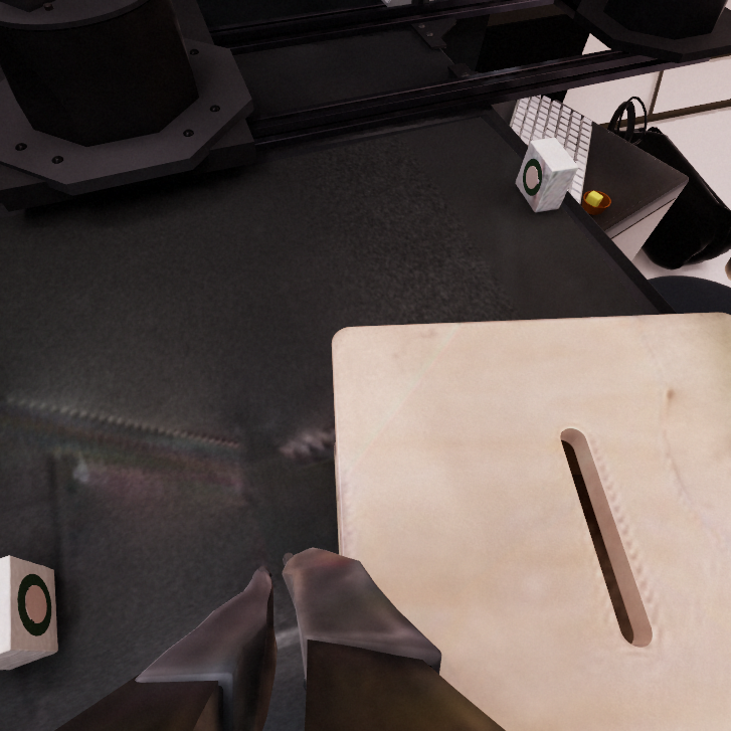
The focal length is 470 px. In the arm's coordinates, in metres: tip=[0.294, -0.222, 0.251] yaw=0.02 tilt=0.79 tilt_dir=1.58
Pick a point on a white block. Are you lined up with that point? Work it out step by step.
White block: at (553, 163)
Spot straight below the gripper: (320, 636)
Error right in the picture ≈ 0.160 m
Error up in the picture ≈ 0.295 m
Picture right, in the arm's axes = (cos(yaw), sin(yaw)) = (cos(0.02), sin(0.02)) = (1.000, 0.020)
Picture up, in the arm's axes = (-sin(yaw), cos(yaw)) = (-0.020, 1.000)
Move = error right · picture right + error up · picture up = 0.160 · (1.000, 0.020) + 0.295 · (-0.020, 1.000) = (0.154, 0.298) m
Target = tip + move = (0.294, -0.222) + (0.154, 0.298) = (0.448, 0.076) m
Distance to move = √(0.154² + 0.298²) = 0.335 m
Lined up (within 0.02 m)? 0.335 ≥ 0.02, so no
